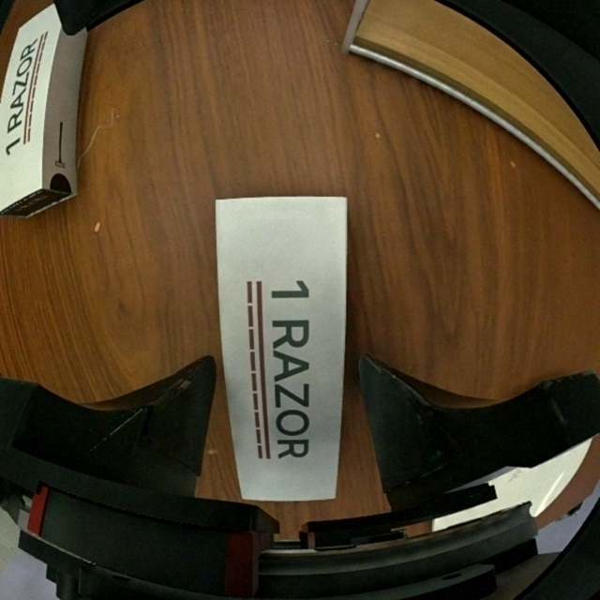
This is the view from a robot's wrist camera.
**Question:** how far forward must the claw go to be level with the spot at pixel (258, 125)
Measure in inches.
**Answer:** ~3.4 inches

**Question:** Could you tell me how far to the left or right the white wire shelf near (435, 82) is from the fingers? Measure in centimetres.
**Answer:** 9.1 centimetres right

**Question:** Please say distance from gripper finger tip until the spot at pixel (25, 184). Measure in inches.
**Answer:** ~7.1 inches

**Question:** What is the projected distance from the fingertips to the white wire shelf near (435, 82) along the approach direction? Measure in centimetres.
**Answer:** ~10.1 centimetres

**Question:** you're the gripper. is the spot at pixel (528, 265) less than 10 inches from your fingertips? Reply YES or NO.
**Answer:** YES

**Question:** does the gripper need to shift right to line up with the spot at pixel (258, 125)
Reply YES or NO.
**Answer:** NO

